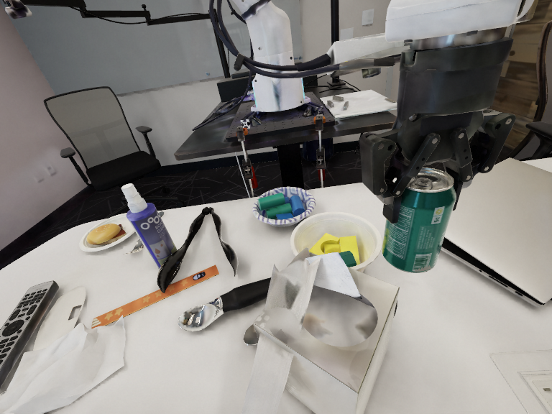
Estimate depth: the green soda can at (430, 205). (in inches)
9.8 in.
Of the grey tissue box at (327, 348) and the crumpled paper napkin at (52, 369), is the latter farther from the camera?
Yes.
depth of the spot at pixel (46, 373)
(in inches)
13.3 in.
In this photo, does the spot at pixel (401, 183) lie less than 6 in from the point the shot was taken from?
No.
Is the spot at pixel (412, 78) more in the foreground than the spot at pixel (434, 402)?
Yes.
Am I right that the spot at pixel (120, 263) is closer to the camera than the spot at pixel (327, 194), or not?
Yes.
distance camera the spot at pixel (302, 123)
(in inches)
26.6 in.
